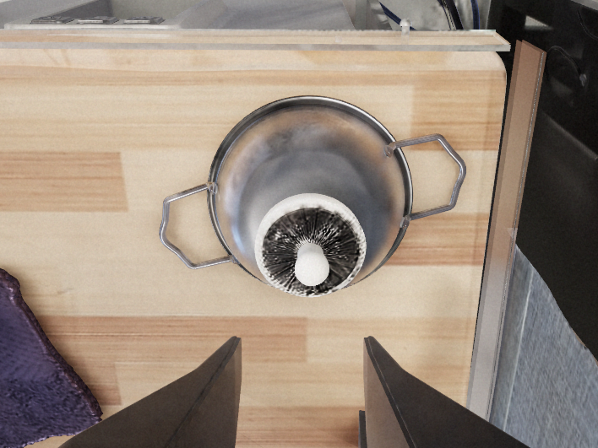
Estimate how far point <203, 278> lies from the silver metal pan at <266, 172> in the physical scene. Tell me briefly. -> Straight line: 0.082 meters.
The white mushroom at <332, 250> and point <225, 302>: which one is nearer to the camera? Tell me briefly. -> The white mushroom at <332, 250> is closer to the camera.
Depth ordering question: point <323, 419> in front of the silver metal pan at <266, 172> relative to the camera? Write 1 for yes and 0 for no. -> 0
If I'm looking through this camera, how far away is point <334, 363>? Tell me briefly. -> It's 0.337 meters away.
Depth ordering question: point <203, 278> in front of point <263, 246> relative to the camera? Write 1 for yes and 0 for no. -> 0
